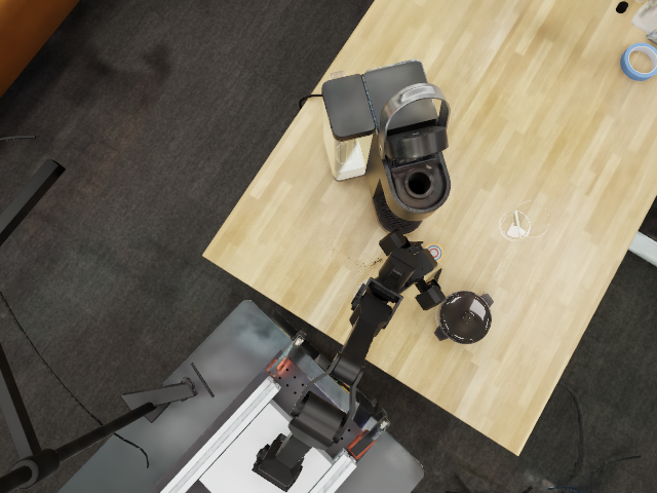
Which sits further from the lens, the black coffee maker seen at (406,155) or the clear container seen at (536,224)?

the clear container

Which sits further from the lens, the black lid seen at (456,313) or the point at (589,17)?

the point at (589,17)

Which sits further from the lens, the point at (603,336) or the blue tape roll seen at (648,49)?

the point at (603,336)

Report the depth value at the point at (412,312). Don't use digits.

one thousand eighty millimetres

